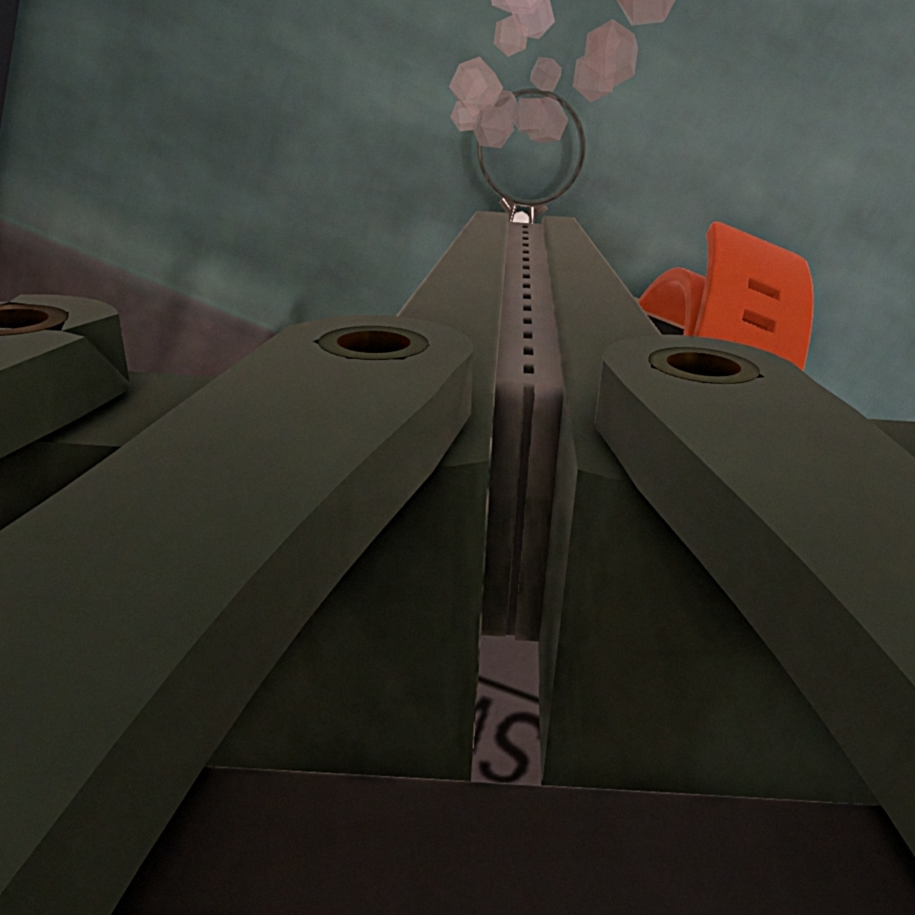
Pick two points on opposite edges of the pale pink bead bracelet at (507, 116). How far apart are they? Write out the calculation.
Actual span ≈ 1.9 cm
Edge pixels: (449, 84), (551, 141)
Span in pixels = sqrt((551 - 449)^2 + (141 - 84)^2) = 117 px
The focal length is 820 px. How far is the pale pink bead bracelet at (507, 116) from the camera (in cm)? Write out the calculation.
Depth = focal length * actual span / span in pixels = 820 * 1.9 / 117 = 13.3 cm
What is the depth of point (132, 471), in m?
0.03
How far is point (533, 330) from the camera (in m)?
0.07
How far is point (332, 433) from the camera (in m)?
0.03
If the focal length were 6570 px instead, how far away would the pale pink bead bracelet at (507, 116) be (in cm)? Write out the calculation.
Depth = focal length * actual span / span in pixels = 6570 * 1.9 / 117 = 106.7 cm
